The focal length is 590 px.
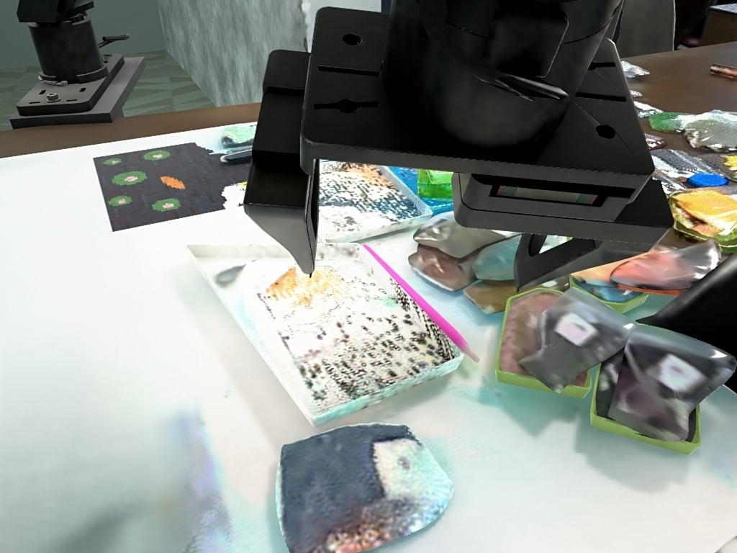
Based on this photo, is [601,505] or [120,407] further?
[120,407]

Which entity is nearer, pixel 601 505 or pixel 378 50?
pixel 378 50

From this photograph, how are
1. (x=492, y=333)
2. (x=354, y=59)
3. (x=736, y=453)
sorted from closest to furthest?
(x=354, y=59)
(x=736, y=453)
(x=492, y=333)

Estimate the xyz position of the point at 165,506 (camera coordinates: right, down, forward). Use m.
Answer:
(-0.079, 0.089, 0.230)

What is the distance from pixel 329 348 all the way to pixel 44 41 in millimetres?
525

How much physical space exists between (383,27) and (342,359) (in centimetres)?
16.2

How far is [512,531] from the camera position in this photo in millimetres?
222

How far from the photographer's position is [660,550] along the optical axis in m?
0.22

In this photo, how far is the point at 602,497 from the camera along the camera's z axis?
0.768 feet

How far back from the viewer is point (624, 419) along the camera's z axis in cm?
25.1

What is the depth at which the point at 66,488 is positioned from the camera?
0.24m

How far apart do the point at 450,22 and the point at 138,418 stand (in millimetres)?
216

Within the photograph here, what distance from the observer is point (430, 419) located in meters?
0.27

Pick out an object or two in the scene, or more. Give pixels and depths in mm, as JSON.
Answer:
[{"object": "translucent grey packet", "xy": [590, 335], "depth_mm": 295}, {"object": "dark purple packet", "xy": [661, 396], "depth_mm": 260}]

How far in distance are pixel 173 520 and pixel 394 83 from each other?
177 millimetres

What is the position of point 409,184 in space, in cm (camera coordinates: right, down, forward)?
(3.3, -7.2, 46.8)

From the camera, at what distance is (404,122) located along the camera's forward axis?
6.61 inches

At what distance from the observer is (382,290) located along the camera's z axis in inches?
13.64
